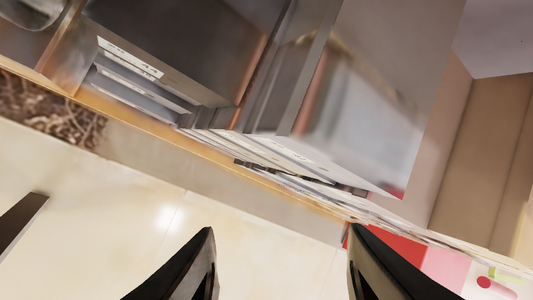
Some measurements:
* **TCP vertical move in camera frame for the surface at 424,51:** up
* **claw tip to the surface at 330,127 distance (millimeters):** 213
* **the surface at 424,51 left/right from fingers (millimeters; use signs: + is left):** -212
* **the surface at 21,12 left-right relation to gripper:** left
* **vertical gripper jog to the surface at 21,12 in wrist frame (millimeters; use signs: + is up):** 74
